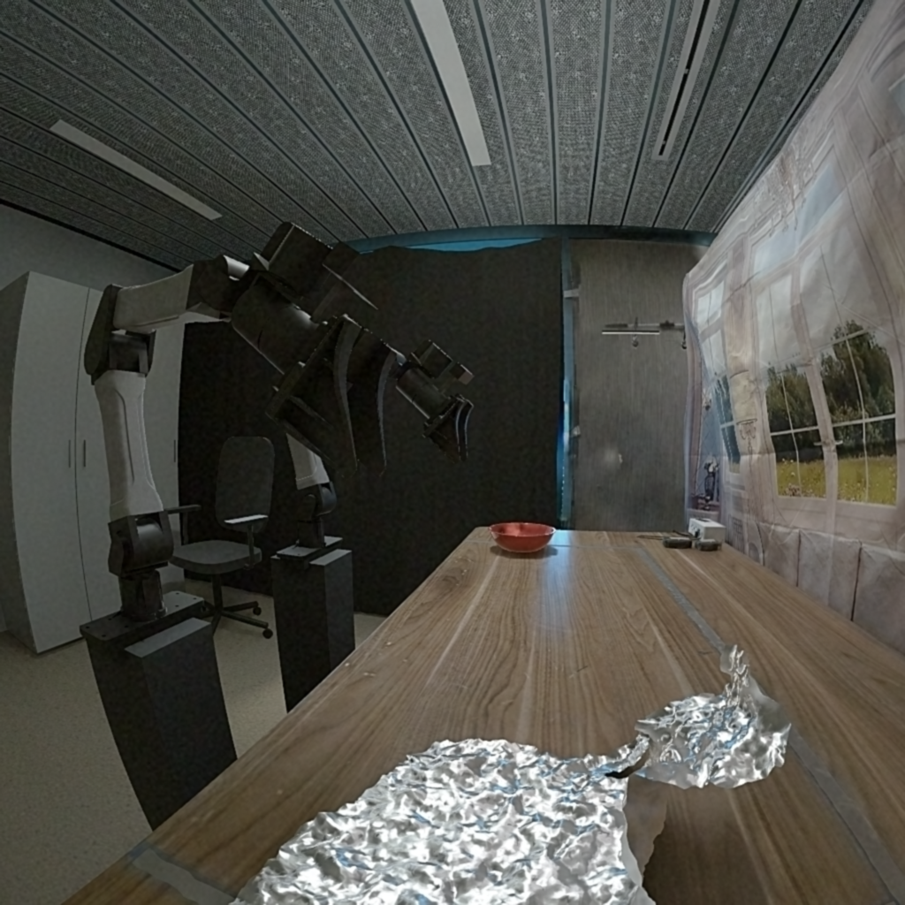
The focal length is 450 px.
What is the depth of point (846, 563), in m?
0.51
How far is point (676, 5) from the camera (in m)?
0.72
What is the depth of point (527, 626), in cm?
60.3
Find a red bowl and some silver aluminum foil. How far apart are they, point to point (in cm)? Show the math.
Red bowl: at (524, 537), depth: about 99.7 cm
Silver aluminum foil: at (495, 825), depth: about 22.2 cm
Difference in the image plane: about 14.5 cm
Depth difference = 99.7 - 22.2 = 77.5 cm
Straight-line distance = sqrt(difference in the image plane^2 + depth difference^2) = sqrt(14.5^2 + 77.5^2) = 78.8 cm
